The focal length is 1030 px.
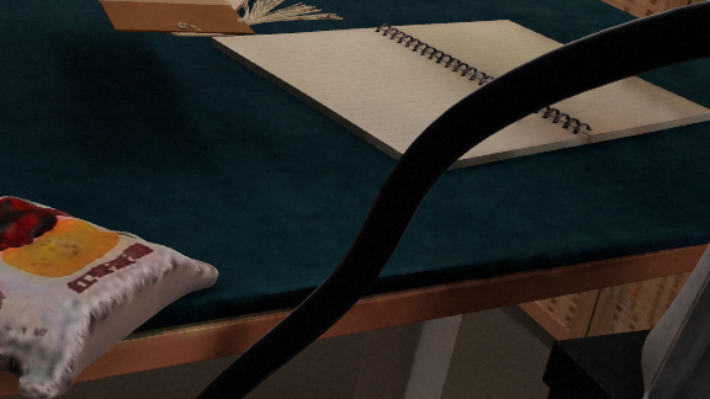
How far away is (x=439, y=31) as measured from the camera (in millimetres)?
814

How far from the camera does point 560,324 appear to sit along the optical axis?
5.873 ft

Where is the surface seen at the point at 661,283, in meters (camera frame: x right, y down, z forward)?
(0.476, 0.131, 1.617)

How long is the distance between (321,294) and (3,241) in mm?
117

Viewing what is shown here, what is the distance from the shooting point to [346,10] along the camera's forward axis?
2.775 ft

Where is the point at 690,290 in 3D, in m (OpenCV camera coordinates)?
(0.121, 0.032, 0.374)

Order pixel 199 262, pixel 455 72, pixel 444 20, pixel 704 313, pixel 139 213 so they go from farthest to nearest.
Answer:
1. pixel 444 20
2. pixel 455 72
3. pixel 139 213
4. pixel 199 262
5. pixel 704 313

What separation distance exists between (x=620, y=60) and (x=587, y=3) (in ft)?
2.625

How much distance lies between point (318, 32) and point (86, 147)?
0.896 ft

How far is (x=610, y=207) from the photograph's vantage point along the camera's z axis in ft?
1.891

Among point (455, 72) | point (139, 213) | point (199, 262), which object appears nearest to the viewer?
point (199, 262)

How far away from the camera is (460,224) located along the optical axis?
20.54 inches

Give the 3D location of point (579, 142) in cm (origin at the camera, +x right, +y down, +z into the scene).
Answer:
(14.2, -3.6, 65.4)

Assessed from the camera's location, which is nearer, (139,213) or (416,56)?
(139,213)

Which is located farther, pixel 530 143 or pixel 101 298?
pixel 530 143

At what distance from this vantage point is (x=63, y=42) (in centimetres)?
65.6

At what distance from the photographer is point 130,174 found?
505 millimetres

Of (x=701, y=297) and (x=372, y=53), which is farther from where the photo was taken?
(x=372, y=53)

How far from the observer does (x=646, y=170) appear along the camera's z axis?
2.094 feet

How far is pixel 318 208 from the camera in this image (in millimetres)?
509

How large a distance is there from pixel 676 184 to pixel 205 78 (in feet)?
0.970

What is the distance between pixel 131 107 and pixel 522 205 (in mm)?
224

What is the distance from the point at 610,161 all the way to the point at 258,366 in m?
0.324
